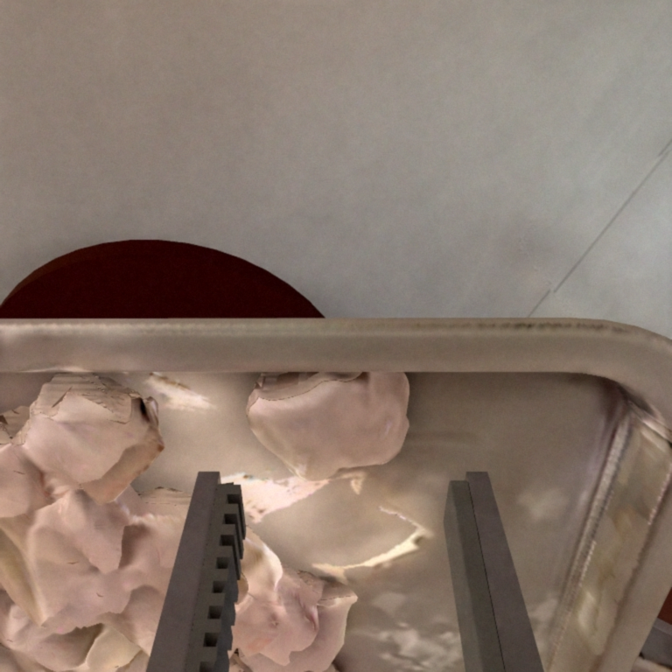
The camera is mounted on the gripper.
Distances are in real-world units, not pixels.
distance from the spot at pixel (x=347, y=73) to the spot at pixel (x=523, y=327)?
The spot at pixel (x=347, y=73) and the spot at pixel (x=523, y=327) are 0.78 m apart.
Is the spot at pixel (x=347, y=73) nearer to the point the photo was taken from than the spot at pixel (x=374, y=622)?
no
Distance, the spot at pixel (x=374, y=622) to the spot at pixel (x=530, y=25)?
Straight-line distance, the spot at pixel (x=374, y=622) to the spot at pixel (x=530, y=25): 0.78 m.
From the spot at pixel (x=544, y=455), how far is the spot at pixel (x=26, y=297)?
The distance of the spot at pixel (x=544, y=455) from the spot at pixel (x=26, y=297) is about 0.96 m.
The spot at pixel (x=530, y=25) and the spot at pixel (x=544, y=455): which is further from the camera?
Of the spot at pixel (x=530, y=25) and the spot at pixel (x=544, y=455), the one sitting further away is the spot at pixel (x=530, y=25).
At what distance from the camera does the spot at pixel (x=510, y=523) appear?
The spot at pixel (x=510, y=523) is at a depth of 0.17 m.
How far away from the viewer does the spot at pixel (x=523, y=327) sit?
Along the camera's viewing axis, the spot at pixel (x=523, y=327) is 0.12 m out.
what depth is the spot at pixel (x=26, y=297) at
The z-distance from the camera to the spot at pixel (x=26, y=297) is 0.98 m.
